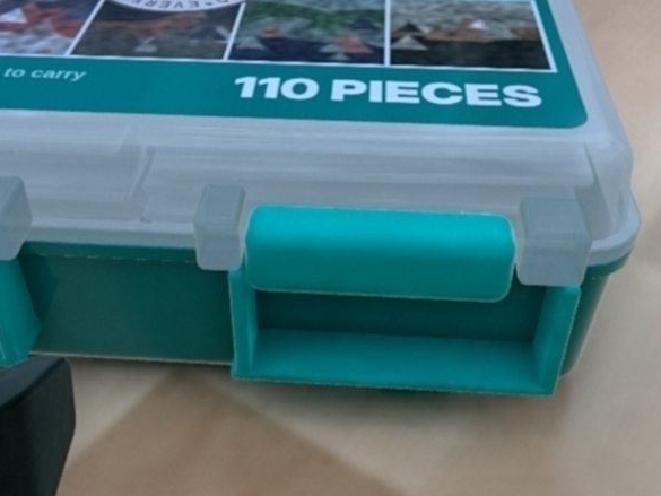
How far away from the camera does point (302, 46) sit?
13.9cm

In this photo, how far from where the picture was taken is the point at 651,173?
19.6 cm

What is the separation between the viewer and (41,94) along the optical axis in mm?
126

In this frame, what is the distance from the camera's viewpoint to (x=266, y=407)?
0.14m

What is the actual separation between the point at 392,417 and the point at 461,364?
0.02m

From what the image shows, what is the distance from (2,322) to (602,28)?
0.645 ft

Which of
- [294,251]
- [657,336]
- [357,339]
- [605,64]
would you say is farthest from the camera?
[605,64]

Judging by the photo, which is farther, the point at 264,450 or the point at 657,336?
the point at 657,336

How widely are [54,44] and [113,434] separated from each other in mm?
63

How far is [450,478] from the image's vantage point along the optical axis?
130 mm

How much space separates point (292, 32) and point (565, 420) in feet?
0.25

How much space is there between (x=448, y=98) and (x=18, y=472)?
7.6 cm

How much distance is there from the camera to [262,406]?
140 millimetres

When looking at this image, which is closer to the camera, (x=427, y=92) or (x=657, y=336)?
(x=427, y=92)

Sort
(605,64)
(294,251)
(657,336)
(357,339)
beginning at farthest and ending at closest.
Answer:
1. (605,64)
2. (657,336)
3. (357,339)
4. (294,251)

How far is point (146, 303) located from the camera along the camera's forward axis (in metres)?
0.13

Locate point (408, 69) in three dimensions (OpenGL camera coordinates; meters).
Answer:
(0.012, 0.027, -0.133)

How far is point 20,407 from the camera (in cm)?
8.9

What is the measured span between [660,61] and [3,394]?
8.09 inches

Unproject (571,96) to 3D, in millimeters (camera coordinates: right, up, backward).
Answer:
(35, 22, -126)

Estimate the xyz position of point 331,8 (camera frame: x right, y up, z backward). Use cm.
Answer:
(0.0, 4.2, -15.0)

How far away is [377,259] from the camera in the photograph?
114mm
